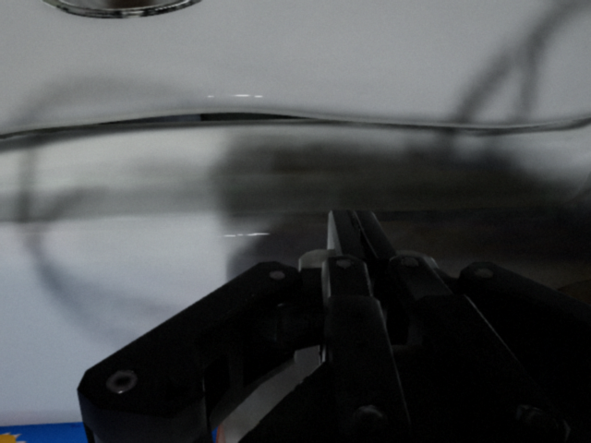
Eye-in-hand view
Looking through the camera, the surface at [562, 217] is about 257 mm away.
The surface at [272, 223] lies at roughly 253 mm from the camera.
The Euclidean distance from the surface at [437, 177] to the surface at [8, 2] measures 245 mm.
The camera sees the surface at [8, 2] at a depth of 248 mm.
The real-world distance between the surface at [272, 223] and the surface at [418, 198] is approximately 81 mm.
Seen from the camera, the surface at [437, 177] lies at a depth of 269 mm.
